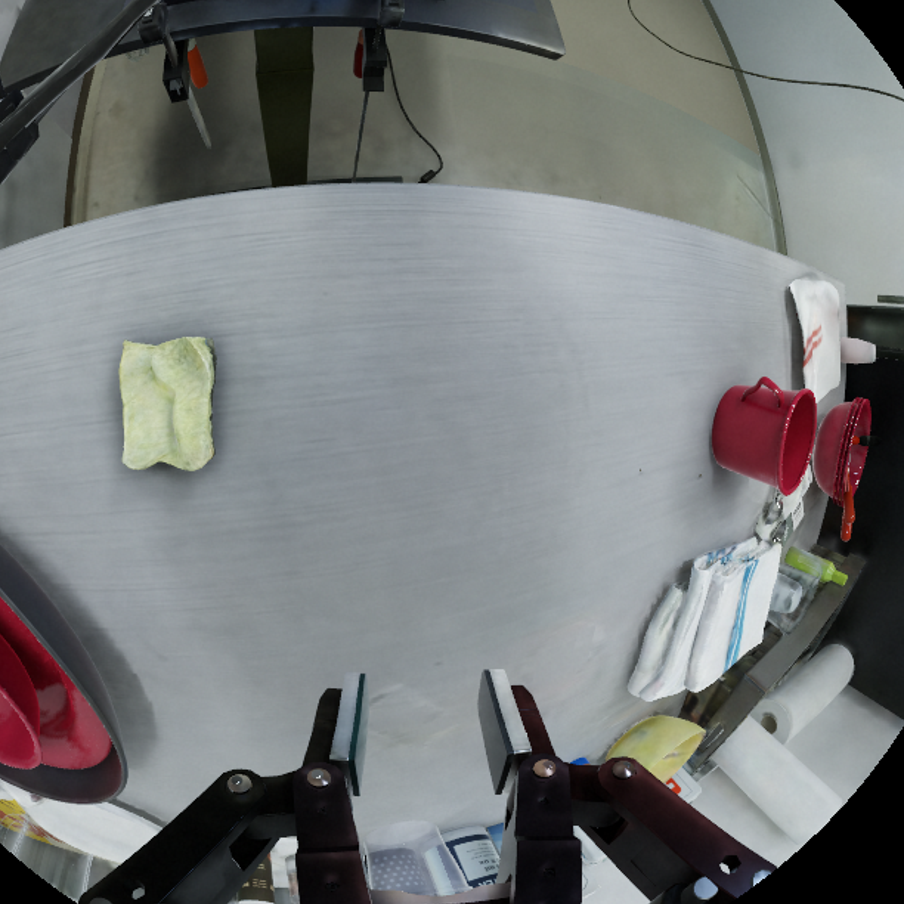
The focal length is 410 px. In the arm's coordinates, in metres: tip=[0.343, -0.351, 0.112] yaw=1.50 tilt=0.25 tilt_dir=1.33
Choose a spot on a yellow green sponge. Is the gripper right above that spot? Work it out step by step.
Yellow green sponge: at (172, 435)
Going straight down, the gripper lands at: (364, 534)
Offset right in the picture ≈ -0.099 m
Offset up in the picture ≈ 0.065 m
Picture right, in the arm's axes = (cos(yaw), sin(yaw)) = (cos(1.50), sin(1.50)) = (0.071, 0.997)
Picture up, in the arm's axes = (-sin(yaw), cos(yaw)) = (-0.997, 0.071)
Move = offset right · picture right + offset up · picture up = -0.099 · (0.071, 0.997) + 0.065 · (-0.997, 0.071) = (-0.072, -0.094) m
Goal = tip + move = (0.343, -0.351) + (-0.072, -0.094) = (0.271, -0.445) m
Distance to move = √((-0.072)² + (-0.094)²) = 0.118 m
Lined up (within 0.02 m)? 0.118 ≥ 0.02, so no
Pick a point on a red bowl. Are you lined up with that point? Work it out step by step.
Red bowl: at (15, 659)
Going straight down, the gripper lands at: (364, 534)
Offset right in the picture ≈ -0.259 m
Offset up in the picture ≈ -0.089 m
Picture right, in the arm's axes = (cos(yaw), sin(yaw)) = (cos(1.50), sin(1.50)) = (0.071, 0.997)
Picture up, in the arm's axes = (-sin(yaw), cos(yaw)) = (-0.997, 0.071)
Move = offset right · picture right + offset up · picture up = -0.259 · (0.071, 0.997) + (-0.089) · (-0.997, 0.071) = (0.070, -0.265) m
Goal = tip + move = (0.343, -0.351) + (0.070, -0.265) = (0.413, -0.616) m
Distance to move = √(0.070² + (-0.265)²) = 0.274 m
Lined up (within 0.02 m)? 0.274 ≥ 0.02, so no
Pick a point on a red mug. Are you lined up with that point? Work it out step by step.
Red mug: at (776, 433)
Going straight down, the gripper lands at: (364, 534)
Offset right in the picture ≈ 0.301 m
Offset up in the picture ≈ 0.053 m
Picture right, in the arm's axes = (cos(yaw), sin(yaw)) = (cos(1.50), sin(1.50)) = (0.071, 0.997)
Picture up, in the arm's axes = (-sin(yaw), cos(yaw)) = (-0.997, 0.071)
Move = offset right · picture right + offset up · picture up = 0.301 · (0.071, 0.997) + 0.053 · (-0.997, 0.071) = (-0.031, 0.304) m
Goal = tip + move = (0.343, -0.351) + (-0.031, 0.304) = (0.312, -0.047) m
Distance to move = √((-0.031)² + 0.304²) = 0.306 m
Lined up (within 0.02 m)? 0.306 ≥ 0.02, so no
